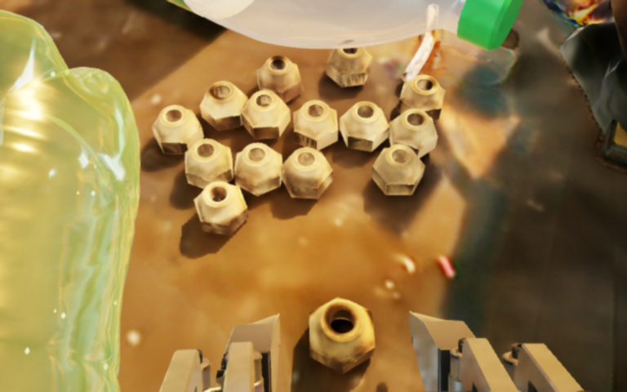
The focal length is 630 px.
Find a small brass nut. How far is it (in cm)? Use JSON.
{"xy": [410, 131], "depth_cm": 28.0}
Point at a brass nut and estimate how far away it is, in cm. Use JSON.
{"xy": [337, 352], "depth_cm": 22.6}
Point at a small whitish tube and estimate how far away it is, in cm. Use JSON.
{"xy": [433, 35], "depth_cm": 32.8}
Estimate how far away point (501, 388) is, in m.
0.124
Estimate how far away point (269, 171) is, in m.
0.272
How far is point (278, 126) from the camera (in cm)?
29.1
